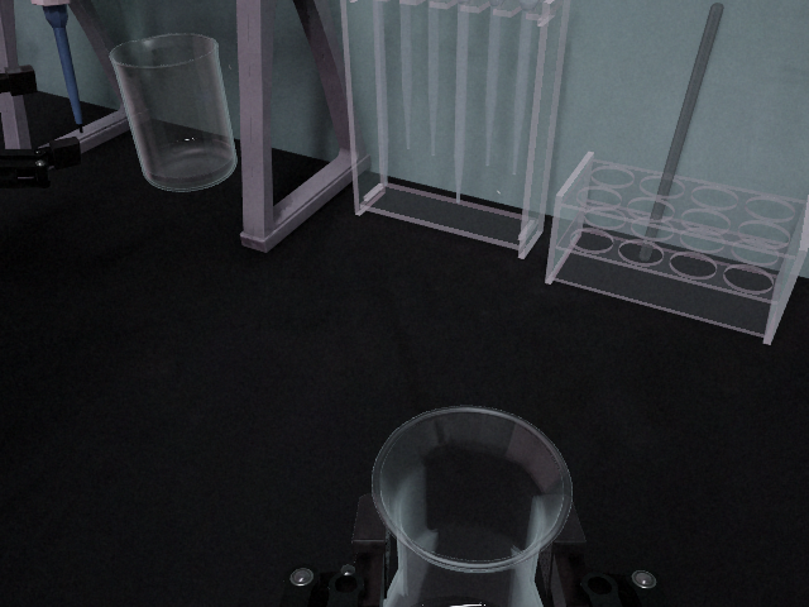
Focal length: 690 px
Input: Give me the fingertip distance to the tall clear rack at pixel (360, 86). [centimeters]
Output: 43.5 cm
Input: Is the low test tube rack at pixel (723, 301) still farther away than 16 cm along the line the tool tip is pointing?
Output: yes
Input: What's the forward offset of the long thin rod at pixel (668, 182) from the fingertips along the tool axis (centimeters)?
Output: 35.2 cm
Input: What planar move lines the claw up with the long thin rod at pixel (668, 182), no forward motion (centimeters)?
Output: right: 16.2 cm; up: 0.7 cm
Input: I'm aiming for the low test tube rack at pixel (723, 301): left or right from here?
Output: right
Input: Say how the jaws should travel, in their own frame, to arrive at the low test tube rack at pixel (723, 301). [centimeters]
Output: right: 19.9 cm; down: 6.8 cm; forward: 31.2 cm
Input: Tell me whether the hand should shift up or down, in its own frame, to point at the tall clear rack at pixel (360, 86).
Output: up
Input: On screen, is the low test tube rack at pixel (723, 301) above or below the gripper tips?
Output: above
